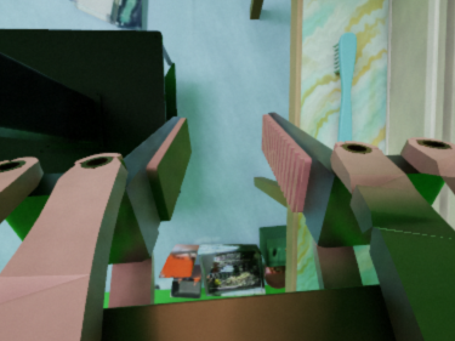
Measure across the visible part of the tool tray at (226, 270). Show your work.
Physical size ≈ 28.8 cm
Edges: (201, 270), (263, 270)
Size in the image = 263 - 201 = 62 px
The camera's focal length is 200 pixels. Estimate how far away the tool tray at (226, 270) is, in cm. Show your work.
Distance from the camera = focal length × physical size / size in the image = 200 × 28.8 / 62 = 92.9 cm
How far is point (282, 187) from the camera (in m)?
0.07
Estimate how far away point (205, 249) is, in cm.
92.6
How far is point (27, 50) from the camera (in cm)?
61.9
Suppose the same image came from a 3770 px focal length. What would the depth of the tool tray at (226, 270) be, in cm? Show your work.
Distance from the camera = focal length × physical size / size in the image = 3770 × 28.8 / 62 = 1751.2 cm
